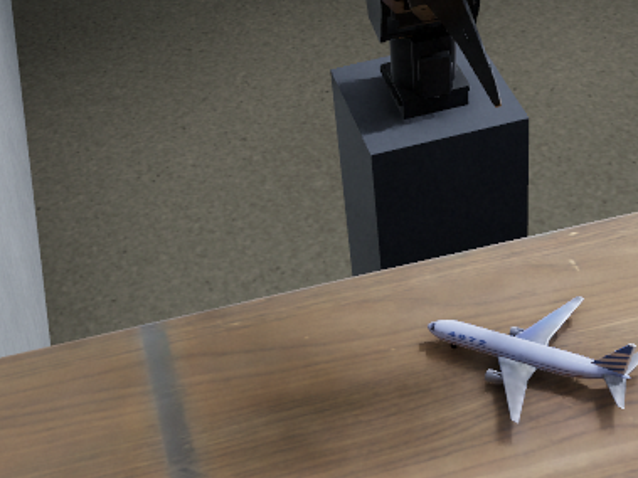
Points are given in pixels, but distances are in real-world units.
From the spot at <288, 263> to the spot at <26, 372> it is 1.4 m.
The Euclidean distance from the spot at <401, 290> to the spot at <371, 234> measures 0.2 m.
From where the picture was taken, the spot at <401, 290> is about 1.0 m away.
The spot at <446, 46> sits 1.1 m from the camera.
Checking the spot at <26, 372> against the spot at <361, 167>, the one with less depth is the spot at <26, 372>.
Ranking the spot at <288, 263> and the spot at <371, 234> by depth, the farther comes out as the spot at <288, 263>.
